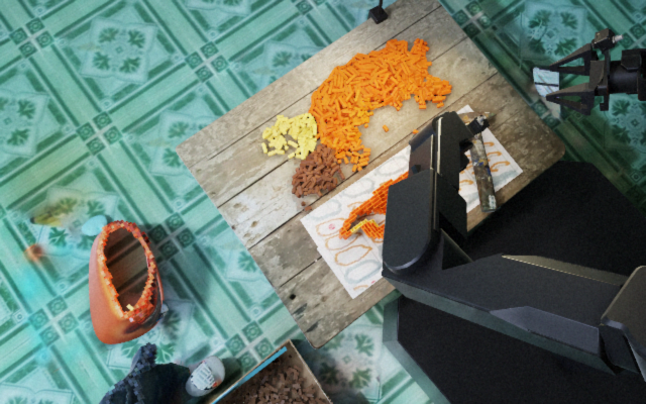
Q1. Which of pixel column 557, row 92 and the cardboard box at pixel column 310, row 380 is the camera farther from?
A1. The cardboard box at pixel column 310, row 380.

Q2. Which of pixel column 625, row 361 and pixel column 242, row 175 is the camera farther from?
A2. Pixel column 242, row 175.

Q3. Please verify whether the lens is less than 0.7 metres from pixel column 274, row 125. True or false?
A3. False.

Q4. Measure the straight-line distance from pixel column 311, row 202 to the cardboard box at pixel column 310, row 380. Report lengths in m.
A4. 0.48 metres.

